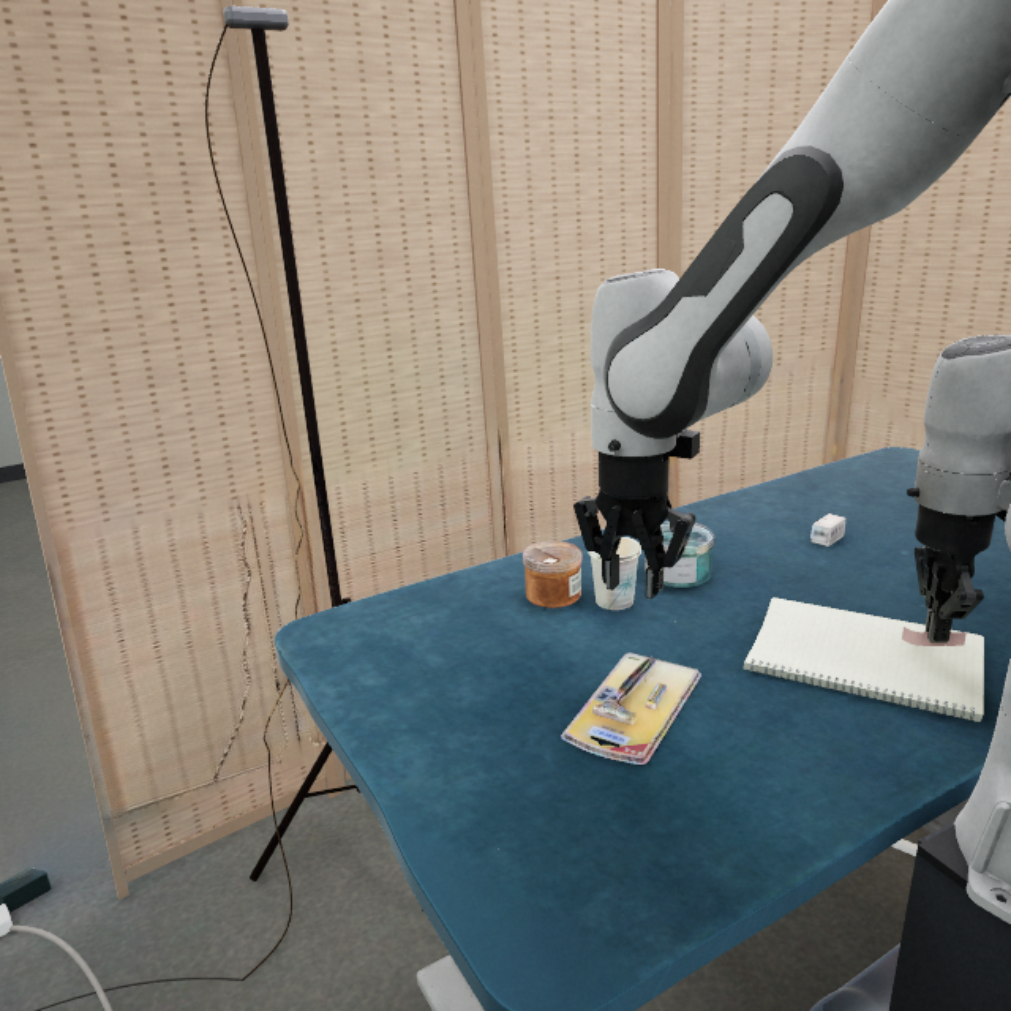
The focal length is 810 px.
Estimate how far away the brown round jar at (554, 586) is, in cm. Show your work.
Real span ≈ 7.8 cm
Opposite edges: (526, 588), (581, 586)
Apparent span = √((581 - 526)² + (588 - 586)²) = 55 px
Distance from the camera = focal length · real span / apparent span = 810 · 7.8 / 55 = 114.9 cm
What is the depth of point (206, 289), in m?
1.388
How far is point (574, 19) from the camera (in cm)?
163.6
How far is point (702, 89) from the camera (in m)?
1.802
